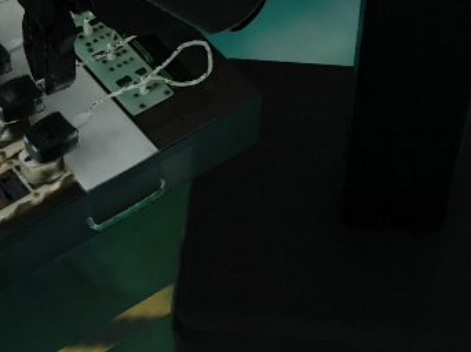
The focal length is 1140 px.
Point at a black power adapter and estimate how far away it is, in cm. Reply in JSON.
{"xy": [19, 106], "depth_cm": 123.8}
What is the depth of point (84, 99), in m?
1.32
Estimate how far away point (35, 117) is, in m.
1.30
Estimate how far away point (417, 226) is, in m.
1.82
